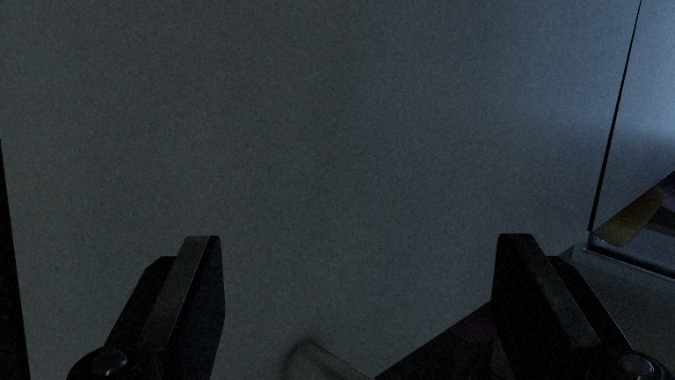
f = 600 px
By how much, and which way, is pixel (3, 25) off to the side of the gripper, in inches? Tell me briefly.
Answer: Best guess: 10.4 in to the left.
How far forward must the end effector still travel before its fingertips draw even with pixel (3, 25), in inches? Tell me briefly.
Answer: About 14.3 in, forward only.
